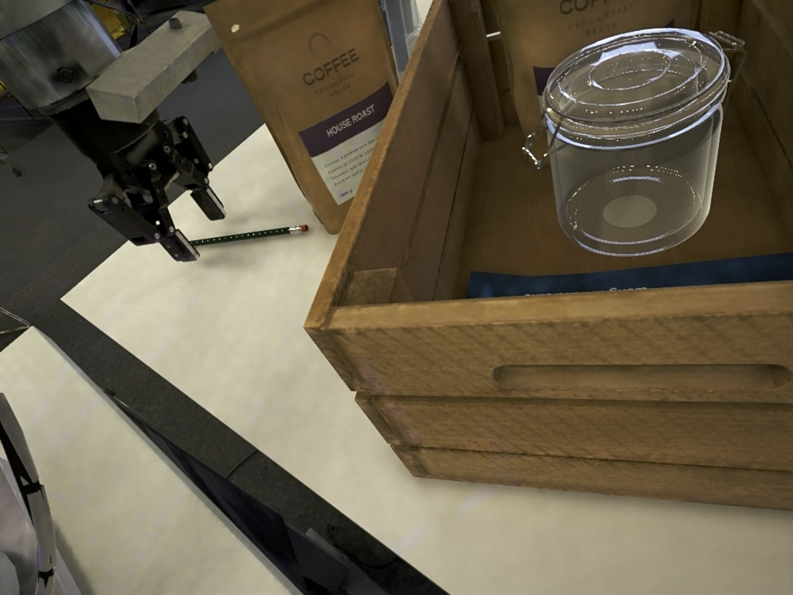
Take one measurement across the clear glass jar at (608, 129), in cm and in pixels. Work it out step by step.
True size ≈ 10.0 cm
Edge pixels: (542, 113), (717, 156)
Apparent size = sqrt((717 - 542)^2 + (156 - 113)^2) = 180 px
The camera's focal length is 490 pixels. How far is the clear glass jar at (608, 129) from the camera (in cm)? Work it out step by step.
Depth = focal length * true size / apparent size = 490 * 10.0 / 180 = 27.2 cm
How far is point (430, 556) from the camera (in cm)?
24.7
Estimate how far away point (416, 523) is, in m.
0.260
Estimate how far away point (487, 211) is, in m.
0.398
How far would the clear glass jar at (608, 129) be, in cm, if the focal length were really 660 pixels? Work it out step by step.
Depth = focal length * true size / apparent size = 660 * 10.0 / 180 = 36.7 cm
